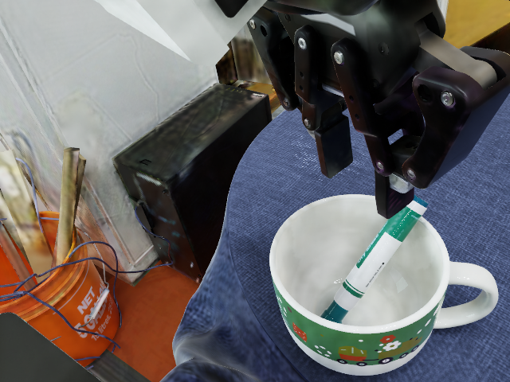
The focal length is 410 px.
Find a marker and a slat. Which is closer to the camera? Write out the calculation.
Marker: pixel (384, 247), depth ≈ 28.8 cm
Slat: pixel (8, 223), depth ≈ 108.1 cm
Depths: 28.8 < 108.1
Closer: marker
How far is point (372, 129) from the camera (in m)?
0.177
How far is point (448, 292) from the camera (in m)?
0.344
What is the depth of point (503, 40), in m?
1.281
